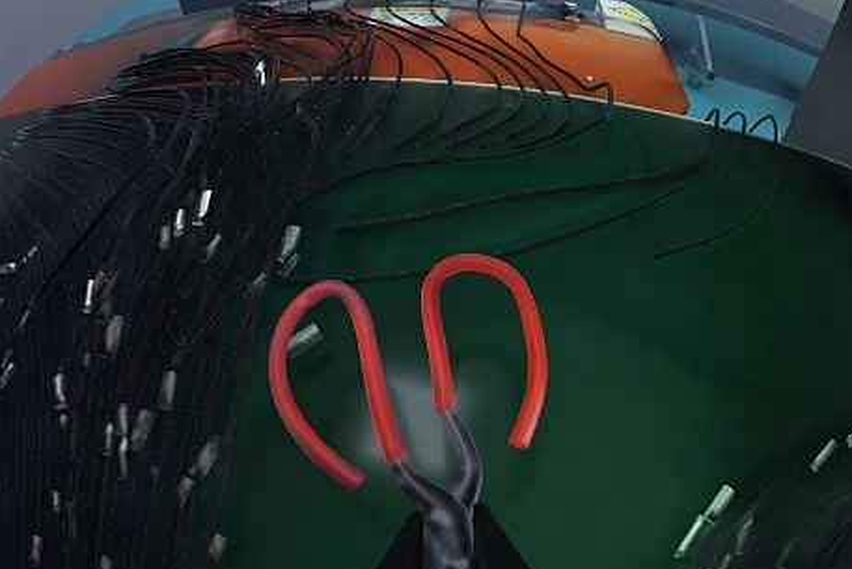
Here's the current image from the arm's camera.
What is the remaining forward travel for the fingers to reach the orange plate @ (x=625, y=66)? 0.280 metres
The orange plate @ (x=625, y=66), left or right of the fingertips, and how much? right by 0.157 metres
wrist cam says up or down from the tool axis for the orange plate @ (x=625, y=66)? up
